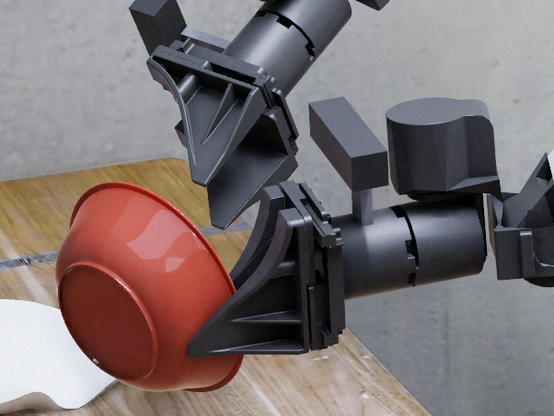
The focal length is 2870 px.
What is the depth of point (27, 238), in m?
2.633
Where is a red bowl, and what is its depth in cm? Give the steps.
Position in the image: (146, 277)
Edges: (133, 184), (157, 390)
Size in pixels = √((157 - 133)² + (390 - 184)²) = 207 px
Physical size ≈ 14.3 cm
Distance from the camera = focal length × physical size / size in pixels = 2870 × 14.3 / 207 = 198.3 cm
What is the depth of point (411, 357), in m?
2.974
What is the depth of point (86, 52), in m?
2.776
